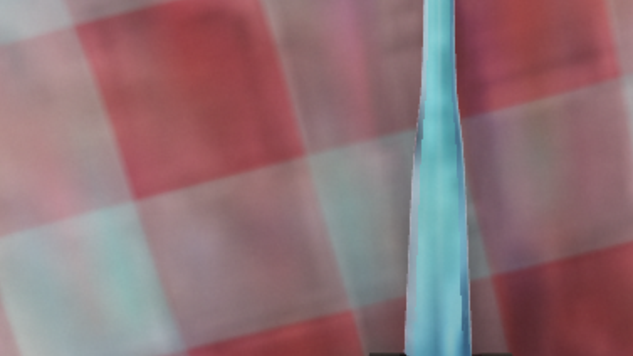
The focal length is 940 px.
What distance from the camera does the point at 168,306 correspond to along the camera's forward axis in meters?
0.180

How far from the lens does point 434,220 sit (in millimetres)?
143

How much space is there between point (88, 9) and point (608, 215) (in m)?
0.099

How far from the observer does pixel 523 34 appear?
0.164 meters

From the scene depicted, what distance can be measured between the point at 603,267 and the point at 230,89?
2.97 inches

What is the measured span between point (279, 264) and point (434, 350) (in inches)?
1.58

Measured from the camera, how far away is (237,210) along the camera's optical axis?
17.5cm

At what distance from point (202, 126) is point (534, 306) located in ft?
0.227

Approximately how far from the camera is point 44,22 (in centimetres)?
17.3

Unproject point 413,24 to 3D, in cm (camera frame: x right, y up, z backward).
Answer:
(1.7, 2.7, -16.6)

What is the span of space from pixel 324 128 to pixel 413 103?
0.054ft

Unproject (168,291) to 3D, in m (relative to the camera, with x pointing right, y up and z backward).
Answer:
(-0.027, -0.021, -0.179)

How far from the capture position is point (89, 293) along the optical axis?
181 millimetres

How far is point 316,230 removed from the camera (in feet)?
0.571

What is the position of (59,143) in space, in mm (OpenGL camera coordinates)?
(-45, 6, -176)

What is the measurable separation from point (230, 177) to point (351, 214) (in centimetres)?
2.3

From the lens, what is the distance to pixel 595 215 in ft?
0.551

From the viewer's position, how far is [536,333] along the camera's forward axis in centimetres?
17.3
